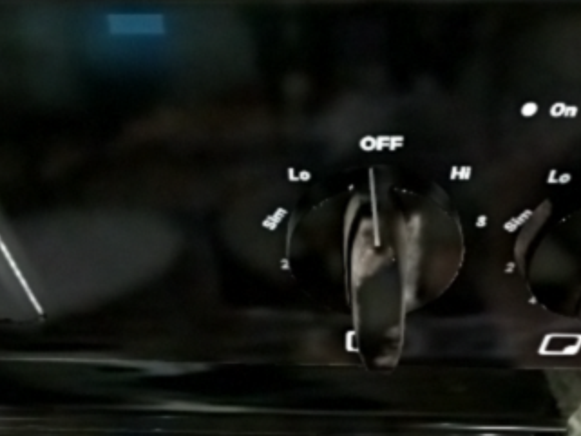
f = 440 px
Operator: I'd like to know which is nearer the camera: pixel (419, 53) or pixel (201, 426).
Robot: pixel (419, 53)
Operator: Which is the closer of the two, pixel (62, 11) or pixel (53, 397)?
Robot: pixel (62, 11)
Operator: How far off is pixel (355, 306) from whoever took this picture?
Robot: 0.108 meters
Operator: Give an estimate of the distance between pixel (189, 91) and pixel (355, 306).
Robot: 0.069 meters
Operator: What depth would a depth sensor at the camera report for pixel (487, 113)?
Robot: 0.108 meters
